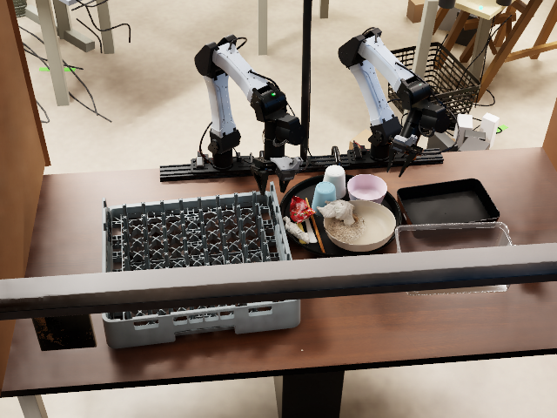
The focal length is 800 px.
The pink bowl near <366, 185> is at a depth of 246 cm.
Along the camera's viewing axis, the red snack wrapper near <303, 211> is 235 cm out.
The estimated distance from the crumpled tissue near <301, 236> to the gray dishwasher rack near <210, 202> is 30 cm.
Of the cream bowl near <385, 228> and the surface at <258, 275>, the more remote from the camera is the cream bowl near <385, 228>.
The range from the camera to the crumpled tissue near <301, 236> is 228 cm.
